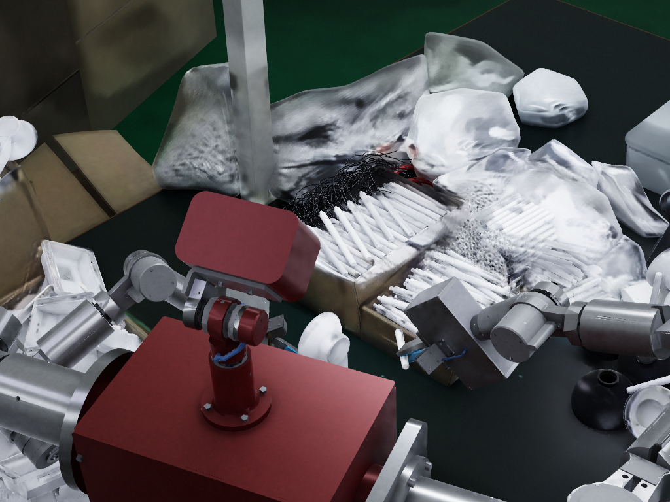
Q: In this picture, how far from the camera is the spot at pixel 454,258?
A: 1.97 m
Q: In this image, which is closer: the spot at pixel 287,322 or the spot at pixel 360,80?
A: The spot at pixel 287,322
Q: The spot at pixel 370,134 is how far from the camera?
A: 2.26 m
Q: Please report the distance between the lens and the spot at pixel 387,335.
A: 1.90 m
